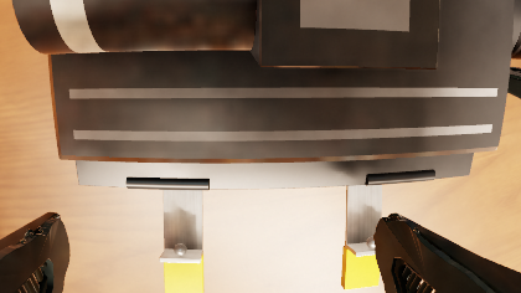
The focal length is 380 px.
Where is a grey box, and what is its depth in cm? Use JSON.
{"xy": [189, 281], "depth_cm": 14.1}
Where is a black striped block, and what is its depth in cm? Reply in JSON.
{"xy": [232, 36], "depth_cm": 6.3}
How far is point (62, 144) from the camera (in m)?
0.094
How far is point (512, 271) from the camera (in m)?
0.050
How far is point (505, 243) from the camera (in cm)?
21.3
